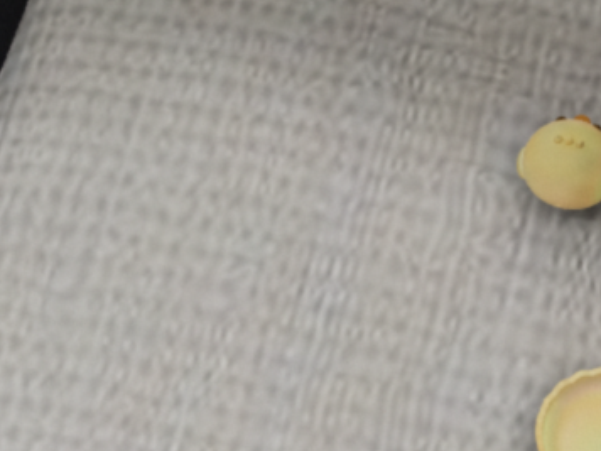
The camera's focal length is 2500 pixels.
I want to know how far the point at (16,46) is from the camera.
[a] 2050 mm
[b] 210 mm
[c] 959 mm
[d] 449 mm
c
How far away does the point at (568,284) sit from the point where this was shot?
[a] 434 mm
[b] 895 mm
b
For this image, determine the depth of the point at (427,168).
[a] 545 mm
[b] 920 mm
b
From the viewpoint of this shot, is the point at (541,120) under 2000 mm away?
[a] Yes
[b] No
a
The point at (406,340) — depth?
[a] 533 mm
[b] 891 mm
b
